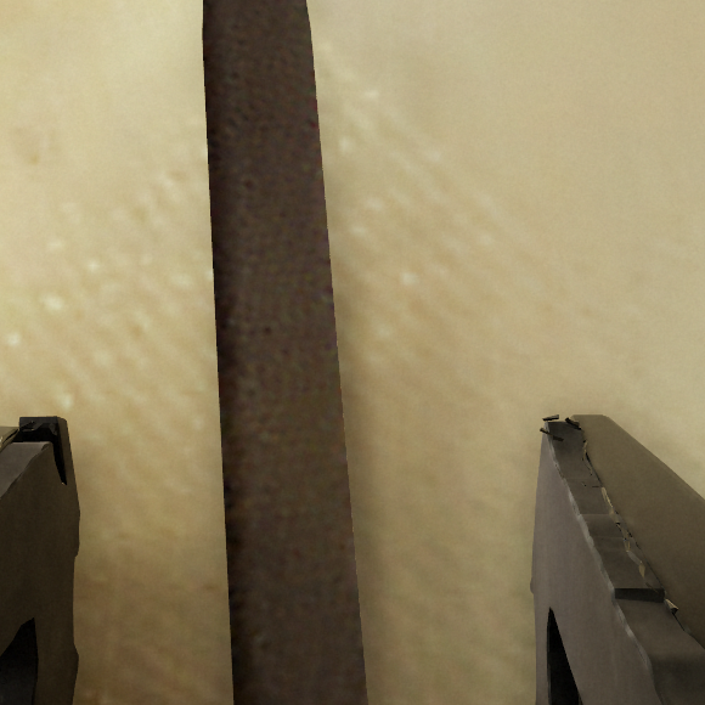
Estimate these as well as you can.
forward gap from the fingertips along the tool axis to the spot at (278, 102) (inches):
1
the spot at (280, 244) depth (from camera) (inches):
4
